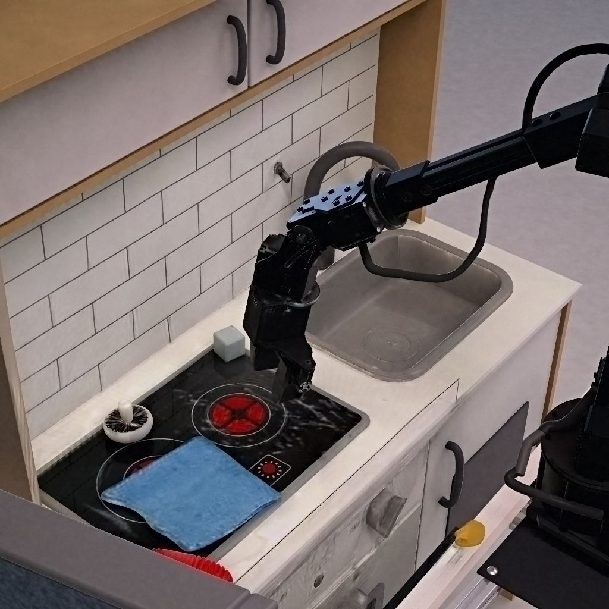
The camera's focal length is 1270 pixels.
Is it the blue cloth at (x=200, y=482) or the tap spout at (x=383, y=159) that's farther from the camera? The tap spout.
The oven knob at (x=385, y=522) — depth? Roughly 4.0 ft.
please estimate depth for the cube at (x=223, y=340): Roughly 4.2 ft.
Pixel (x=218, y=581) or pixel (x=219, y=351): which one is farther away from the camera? Pixel (x=219, y=351).
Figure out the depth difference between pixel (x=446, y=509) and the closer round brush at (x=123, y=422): Roughly 0.6 ft.
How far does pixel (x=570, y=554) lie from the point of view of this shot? Roughly 3.5 ft.
